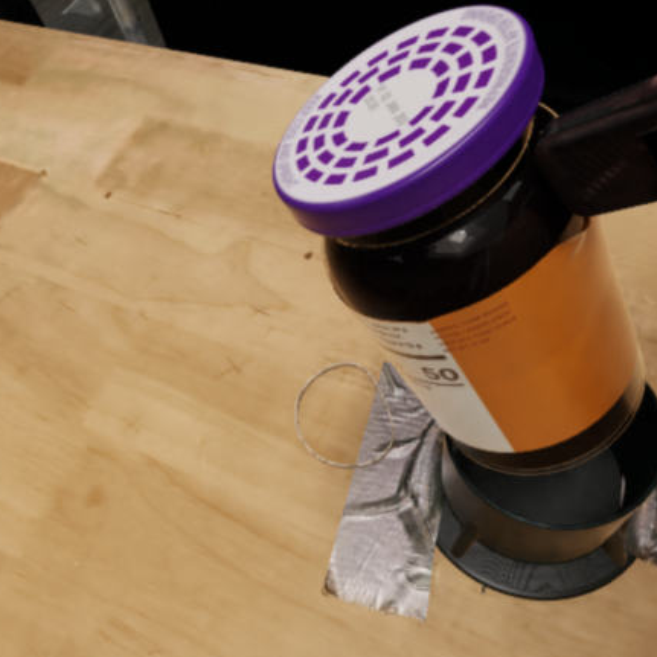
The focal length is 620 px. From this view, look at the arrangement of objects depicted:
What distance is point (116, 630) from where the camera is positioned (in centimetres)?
27.8

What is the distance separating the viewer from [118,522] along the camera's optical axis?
0.31 meters

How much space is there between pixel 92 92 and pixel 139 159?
0.327ft

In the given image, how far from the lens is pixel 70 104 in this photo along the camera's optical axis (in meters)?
0.51

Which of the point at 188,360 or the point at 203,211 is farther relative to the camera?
the point at 203,211

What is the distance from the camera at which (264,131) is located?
45.0 centimetres

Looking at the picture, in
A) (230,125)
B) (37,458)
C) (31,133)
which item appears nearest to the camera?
(37,458)

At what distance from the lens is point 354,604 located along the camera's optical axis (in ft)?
0.88

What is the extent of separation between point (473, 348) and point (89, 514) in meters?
0.24

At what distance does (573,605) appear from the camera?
0.26 metres

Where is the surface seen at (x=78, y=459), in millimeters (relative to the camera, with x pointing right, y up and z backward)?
(-138, -72, -331)

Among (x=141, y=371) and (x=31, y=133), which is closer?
(x=141, y=371)

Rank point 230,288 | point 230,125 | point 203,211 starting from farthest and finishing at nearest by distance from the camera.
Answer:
point 230,125, point 203,211, point 230,288

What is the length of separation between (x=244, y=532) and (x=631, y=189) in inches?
9.14

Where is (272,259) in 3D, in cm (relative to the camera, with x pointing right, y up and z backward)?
(-3.5, 4.1, -38.6)

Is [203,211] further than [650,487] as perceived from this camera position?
Yes

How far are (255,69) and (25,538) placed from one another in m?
0.37

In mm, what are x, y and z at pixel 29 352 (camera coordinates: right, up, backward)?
(-185, -15, -376)

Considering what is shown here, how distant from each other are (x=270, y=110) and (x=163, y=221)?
117 millimetres

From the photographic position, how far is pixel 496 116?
0.12 metres

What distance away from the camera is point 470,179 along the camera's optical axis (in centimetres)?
12.7

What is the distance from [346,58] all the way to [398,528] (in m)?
0.67

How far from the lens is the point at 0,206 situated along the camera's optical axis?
0.45 m
